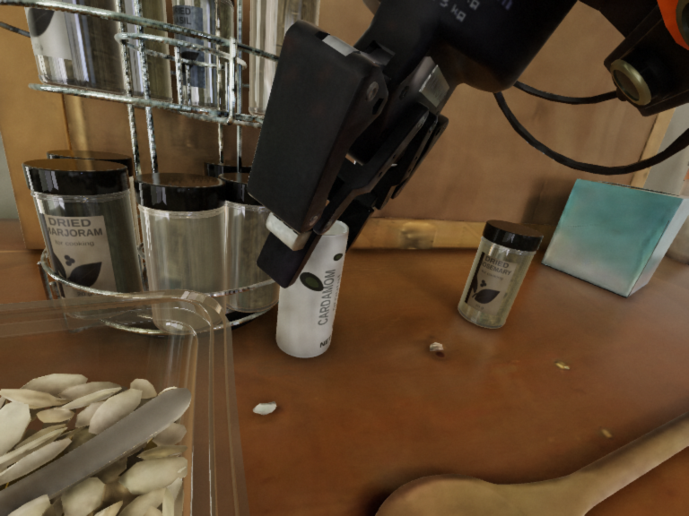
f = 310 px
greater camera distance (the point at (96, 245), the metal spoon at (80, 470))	the point at (96, 245)
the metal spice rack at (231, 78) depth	13.5 centimetres
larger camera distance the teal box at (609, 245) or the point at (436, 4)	the teal box at (609, 245)
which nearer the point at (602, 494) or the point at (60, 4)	the point at (60, 4)
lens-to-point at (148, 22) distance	11.8 centimetres
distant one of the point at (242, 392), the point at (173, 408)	the point at (242, 392)
